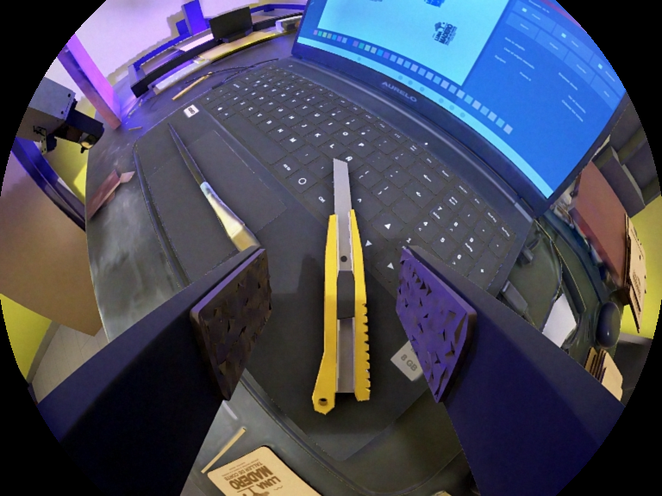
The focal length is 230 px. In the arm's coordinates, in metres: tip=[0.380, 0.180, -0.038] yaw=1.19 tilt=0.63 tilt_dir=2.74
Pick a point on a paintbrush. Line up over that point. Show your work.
Paintbrush: at (243, 242)
Going straight down, the gripper lands at: (333, 298)
Error right in the image ≈ -0.054 m
Error up in the image ≈ 0.033 m
Image right, in the arm's axes = (cos(yaw), sin(yaw)) = (cos(1.19), sin(1.19)) = (0.372, 0.928)
Image up, in the arm's axes = (-sin(yaw), cos(yaw)) = (-0.928, 0.372)
Move = error right × image right + error up × image up = -0.054 × (0.372, 0.928) + 0.033 × (-0.928, 0.372) = (-0.051, -0.038) m
Target = tip + move = (0.380, 0.180) + (-0.051, -0.038) = (0.329, 0.142) m
Length of the move = √((-0.051)² + (-0.038)²) = 0.064 m
Lined up already (within 0.02 m)? 0.064 ≥ 0.02, so no
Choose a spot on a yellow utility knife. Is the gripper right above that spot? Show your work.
Yellow utility knife: at (344, 359)
Going straight down, the gripper lands at: (333, 298)
Error right in the image ≈ 0.006 m
Error up in the image ≈ -0.031 m
Image right, in the arm's axes = (cos(yaw), sin(yaw)) = (cos(1.19), sin(1.19)) = (0.372, 0.928)
Image up, in the arm's axes = (-sin(yaw), cos(yaw)) = (-0.928, 0.372)
Move = error right × image right + error up × image up = 0.006 × (0.372, 0.928) + (-0.031) × (-0.928, 0.372) = (0.031, -0.006) m
Target = tip + move = (0.380, 0.180) + (0.031, -0.006) = (0.411, 0.174) m
Length of the move = √(0.031² + (-0.006)²) = 0.032 m
Lined up (within 0.02 m)? 0.032 ≥ 0.02, so no
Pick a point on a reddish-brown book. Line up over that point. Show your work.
Reddish-brown book: at (585, 211)
Going straight down, the gripper lands at: (333, 298)
Error right in the image ≈ 0.307 m
Error up in the image ≈ 0.082 m
Image right, in the arm's axes = (cos(yaw), sin(yaw)) = (cos(1.19), sin(1.19)) = (0.372, 0.928)
Image up, in the arm's axes = (-sin(yaw), cos(yaw)) = (-0.928, 0.372)
Move = error right × image right + error up × image up = 0.307 × (0.372, 0.928) + 0.082 × (-0.928, 0.372) = (0.038, 0.315) m
Target = tip + move = (0.380, 0.180) + (0.038, 0.315) = (0.418, 0.495) m
Length of the move = √(0.038² + 0.315²) = 0.317 m
Lined up already (within 0.02 m)? 0.317 ≥ 0.02, so no
